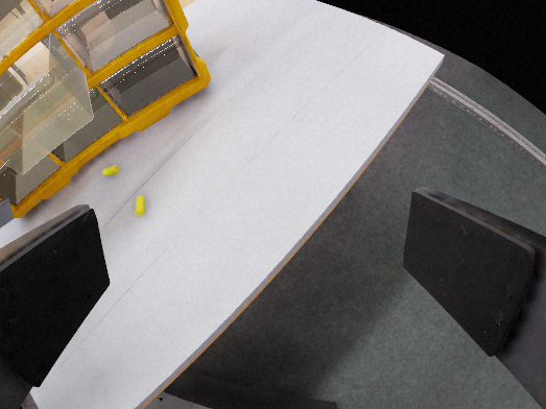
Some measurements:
please estimate depth for the spot at pixel (93, 397)
(Unit: metres) Roughly is fine.
Estimated at 0.26 meters.
Depth comparison between the spot at pixel (413, 17) and the spot at pixel (247, 46): which is farther?
The spot at pixel (413, 17), by depth.
The spot at pixel (535, 234) — depth in metres? Roughly is fine.
The spot at pixel (535, 234) sits about 0.04 meters away.
what is distance between the spot at pixel (212, 93) and the spot at pixel (93, 397)
(Unit: metres) Roughly is fine.
The distance is about 0.44 meters.
please estimate depth for the spot at pixel (212, 93)
(Unit: metres) Roughly is fine.
About 0.41 meters from the camera.
Judging from the image, how far is the spot at pixel (413, 17) from the spot at pixel (247, 46) in metres? Roughly is fine.
I'd say 1.19 meters.
